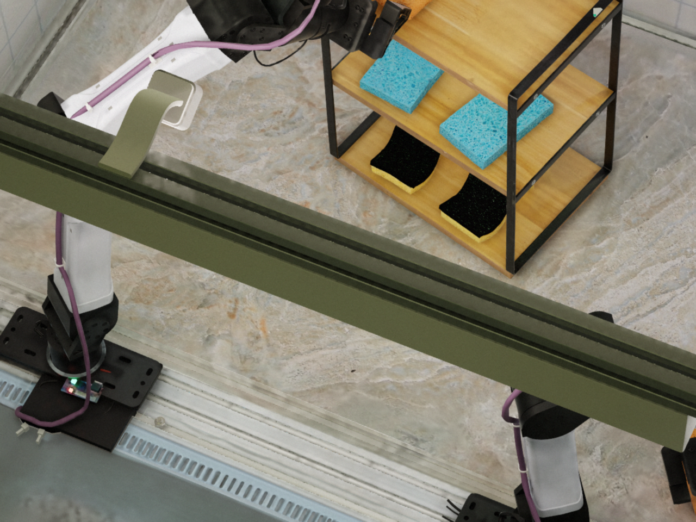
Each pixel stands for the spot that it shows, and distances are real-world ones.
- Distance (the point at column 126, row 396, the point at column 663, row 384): 4.0 feet
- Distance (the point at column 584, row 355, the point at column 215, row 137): 4.5 feet
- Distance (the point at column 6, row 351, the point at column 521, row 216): 2.2 feet
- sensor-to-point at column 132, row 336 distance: 11.0 feet
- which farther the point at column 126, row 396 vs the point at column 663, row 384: the point at column 126, row 396
